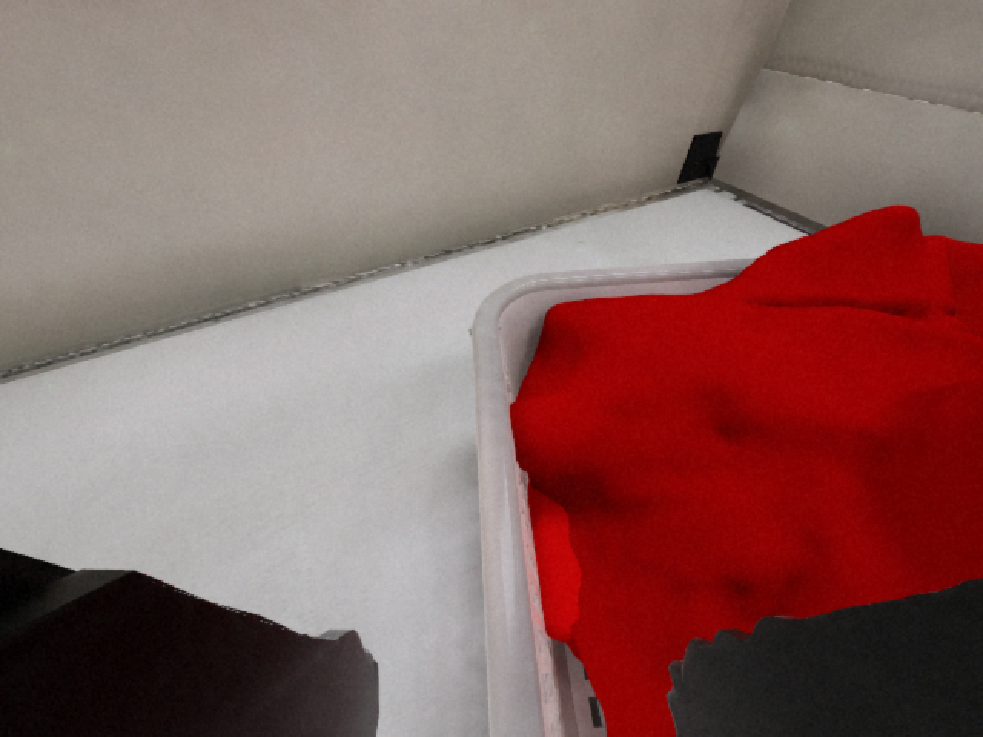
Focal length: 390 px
L/R of the spot at (547, 370) w.r.t. gripper ... Right
depth of the spot at (547, 370) ... 20 cm
lateral correction for the spot at (863, 321) ... Right by 16 cm
the spot at (34, 54) offset from fingertips along pointing direction ... 17 cm
gripper approach distance the spot at (863, 321) ... 11 cm
